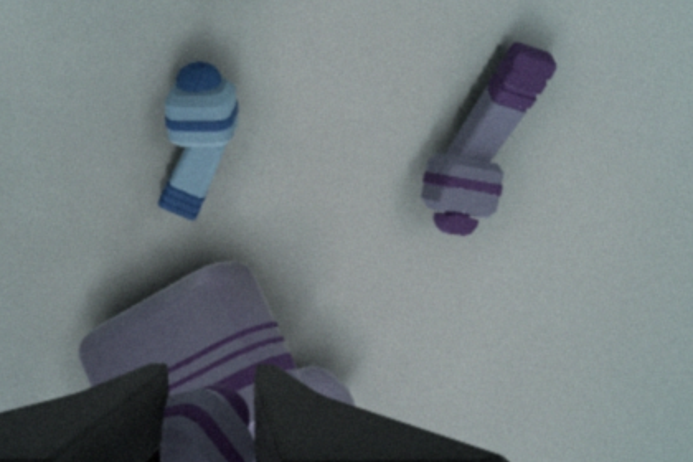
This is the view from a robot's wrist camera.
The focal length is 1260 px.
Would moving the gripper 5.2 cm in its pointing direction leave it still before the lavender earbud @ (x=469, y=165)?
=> yes
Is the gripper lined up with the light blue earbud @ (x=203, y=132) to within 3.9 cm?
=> yes
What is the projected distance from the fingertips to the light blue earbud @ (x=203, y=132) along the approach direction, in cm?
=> 8.2 cm
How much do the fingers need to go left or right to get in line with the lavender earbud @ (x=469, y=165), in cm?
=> 4.7 cm right
